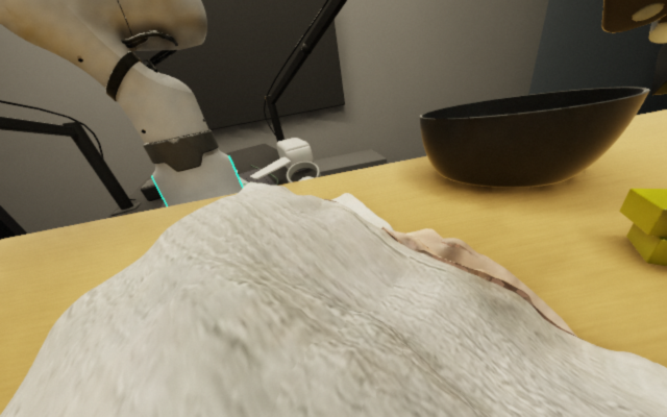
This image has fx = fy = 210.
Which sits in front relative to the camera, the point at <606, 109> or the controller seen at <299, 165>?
The point at <606, 109>
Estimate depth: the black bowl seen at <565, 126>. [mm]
150 mm
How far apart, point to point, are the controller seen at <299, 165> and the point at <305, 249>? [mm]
544 mm
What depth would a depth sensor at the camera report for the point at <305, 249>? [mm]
66 mm
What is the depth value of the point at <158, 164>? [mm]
381 mm
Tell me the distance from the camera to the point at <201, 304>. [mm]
41 mm
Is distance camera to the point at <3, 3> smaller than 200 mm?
No
